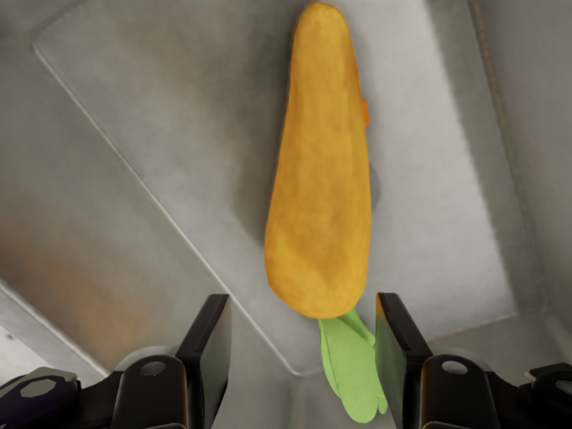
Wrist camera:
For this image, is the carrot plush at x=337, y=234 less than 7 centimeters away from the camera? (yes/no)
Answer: No
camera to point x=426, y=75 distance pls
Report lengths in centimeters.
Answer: 14.2 centimeters
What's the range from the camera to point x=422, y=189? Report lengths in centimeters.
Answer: 16.7 centimeters
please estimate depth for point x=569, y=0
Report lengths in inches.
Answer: 3.4 inches
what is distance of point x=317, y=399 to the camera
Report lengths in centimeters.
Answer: 22.4 centimeters
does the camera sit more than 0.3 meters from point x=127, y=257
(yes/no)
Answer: No
